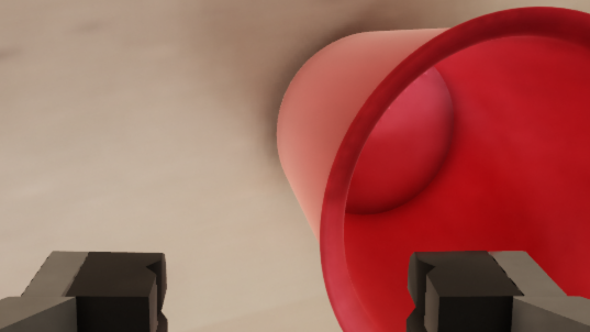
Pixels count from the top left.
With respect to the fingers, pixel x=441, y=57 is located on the right.
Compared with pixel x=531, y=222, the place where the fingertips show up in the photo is lower.
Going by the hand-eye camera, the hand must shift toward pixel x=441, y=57 up.
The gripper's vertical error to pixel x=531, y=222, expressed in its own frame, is 0.015 m down.
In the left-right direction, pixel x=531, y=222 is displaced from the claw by 0.061 m to the right.
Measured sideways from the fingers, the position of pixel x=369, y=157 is 0.028 m to the right.
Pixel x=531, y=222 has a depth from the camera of 0.188 m.
